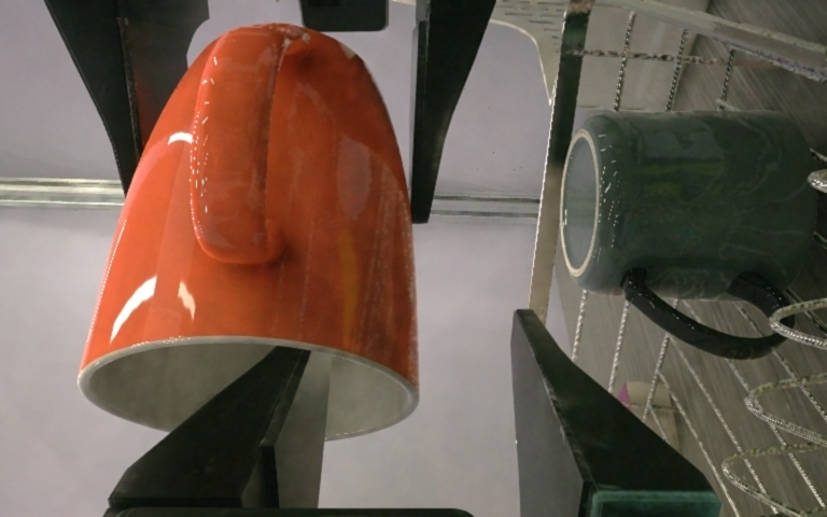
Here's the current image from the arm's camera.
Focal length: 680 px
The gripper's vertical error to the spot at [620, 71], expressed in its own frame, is 5.9cm up.
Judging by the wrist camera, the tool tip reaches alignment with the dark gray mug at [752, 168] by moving up.
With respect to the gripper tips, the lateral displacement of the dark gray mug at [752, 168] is 13.8cm right.
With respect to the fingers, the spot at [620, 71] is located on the right.
